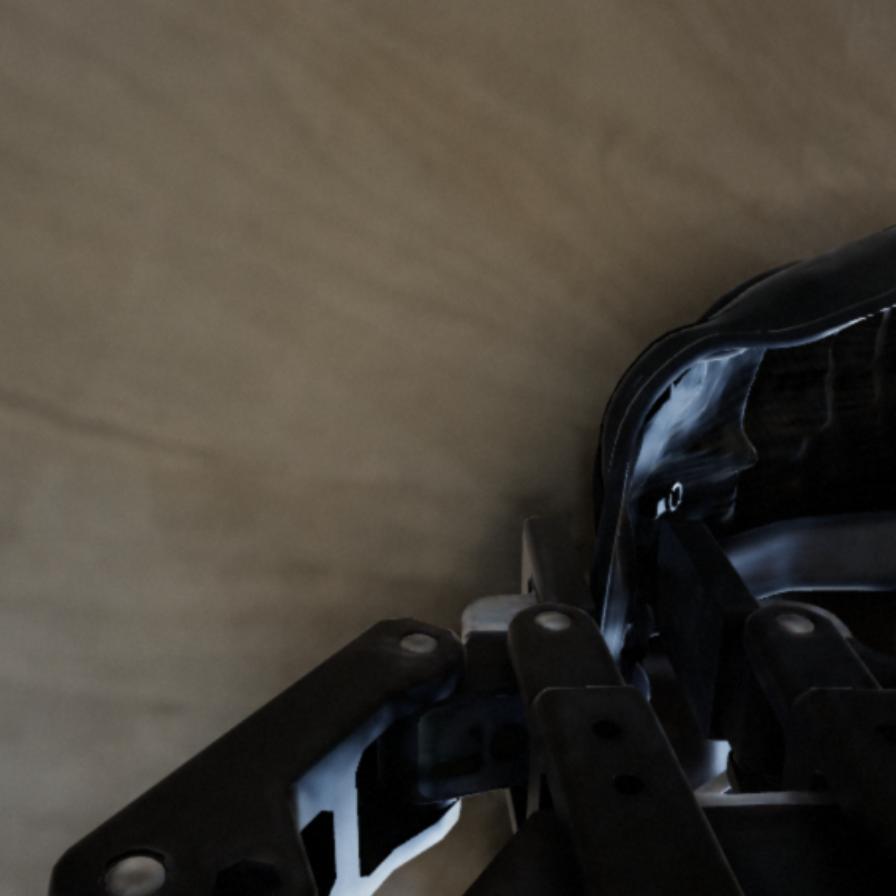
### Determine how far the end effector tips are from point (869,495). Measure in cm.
11.5 cm

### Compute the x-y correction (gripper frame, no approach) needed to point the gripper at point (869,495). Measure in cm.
8.3 cm to the right, 1.6 cm down

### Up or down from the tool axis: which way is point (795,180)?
up

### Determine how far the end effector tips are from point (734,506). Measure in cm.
5.9 cm

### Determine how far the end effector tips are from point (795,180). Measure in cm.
11.2 cm

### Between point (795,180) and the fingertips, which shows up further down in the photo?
the fingertips

